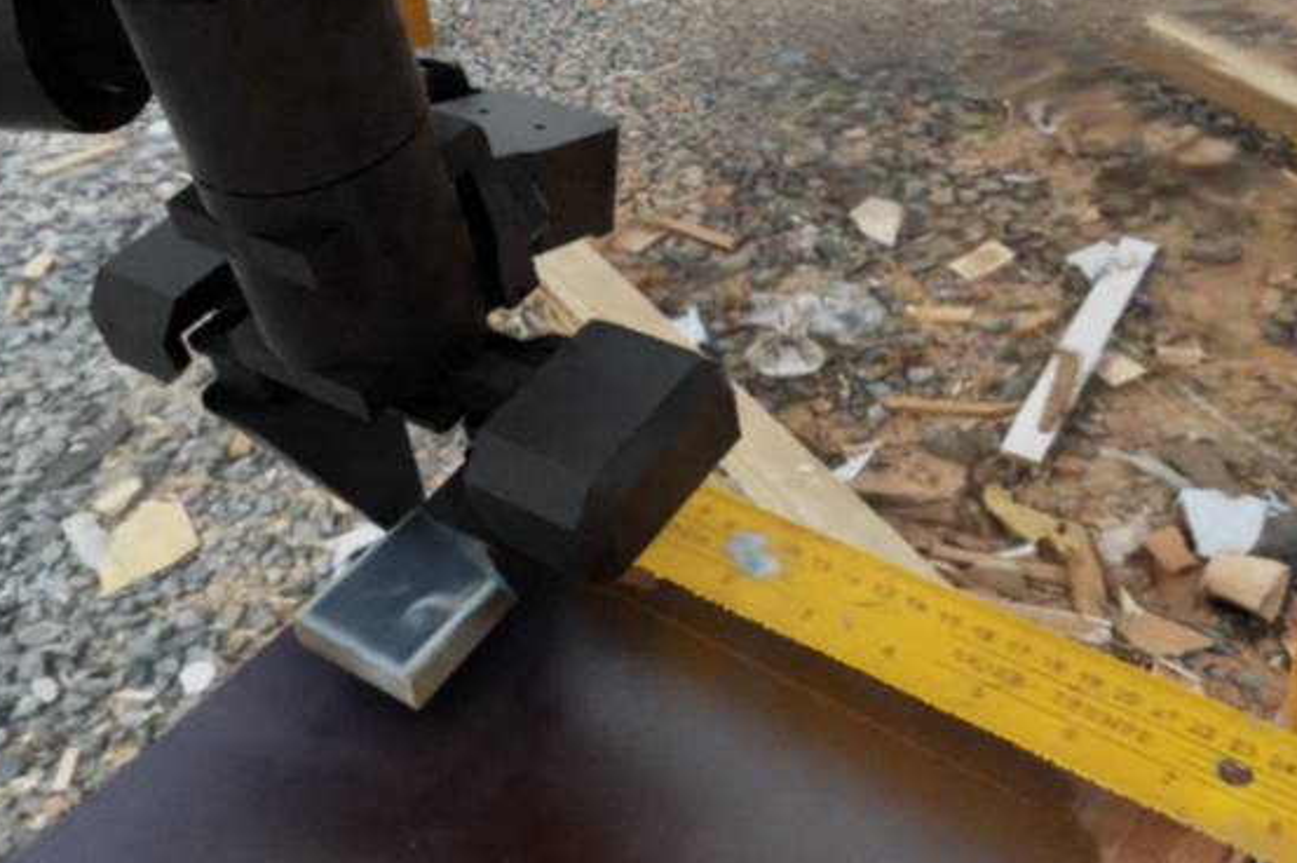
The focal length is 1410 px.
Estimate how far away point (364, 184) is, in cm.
31.0
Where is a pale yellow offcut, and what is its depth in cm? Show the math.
Position in the image: (153, 540)
Endpoints: (117, 564), (177, 525)
Apparent size = sqrt((177 - 117)^2 + (564 - 525)^2) = 72 px
Actual size ≈ 6.3 cm
Depth = focal length * actual size / apparent size = 1410 * 6.3 / 72 = 123.4 cm
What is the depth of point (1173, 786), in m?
0.35
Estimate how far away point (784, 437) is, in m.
1.22
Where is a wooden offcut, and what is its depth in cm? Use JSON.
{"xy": [1241, 589], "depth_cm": 114.7}
